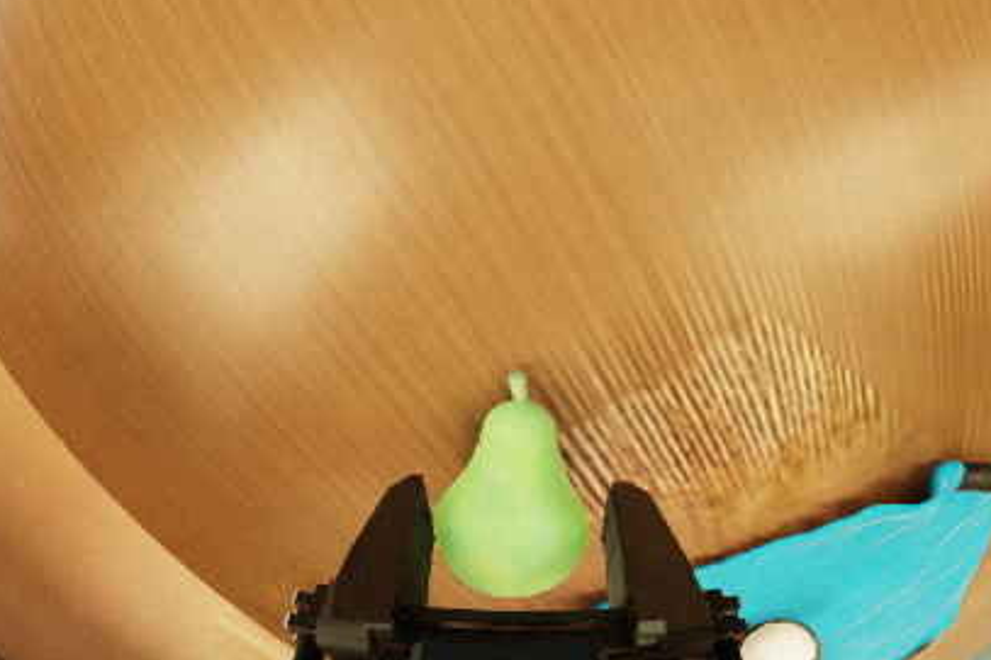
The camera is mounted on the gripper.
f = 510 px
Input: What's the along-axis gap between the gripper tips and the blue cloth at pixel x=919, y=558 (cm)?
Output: Only counting the approach direction, the blue cloth at pixel x=919, y=558 is forward of the fingertip plane by 1.4 cm.
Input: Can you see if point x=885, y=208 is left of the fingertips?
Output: No
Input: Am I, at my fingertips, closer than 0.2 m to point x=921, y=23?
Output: Yes
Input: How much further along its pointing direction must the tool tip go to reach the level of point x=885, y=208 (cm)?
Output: The forward offset of point x=885, y=208 from the gripper's fingertips along the approach axis is 1.8 cm.
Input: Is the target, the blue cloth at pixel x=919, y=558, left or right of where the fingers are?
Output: Aligning the TCP with the blue cloth at pixel x=919, y=558 requires a shift to the right.
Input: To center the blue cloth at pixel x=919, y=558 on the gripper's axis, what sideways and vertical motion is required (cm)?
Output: Aligning the claw with the blue cloth at pixel x=919, y=558 in gripper coordinates takes 20.1 cm to the right and 8.8 cm down.
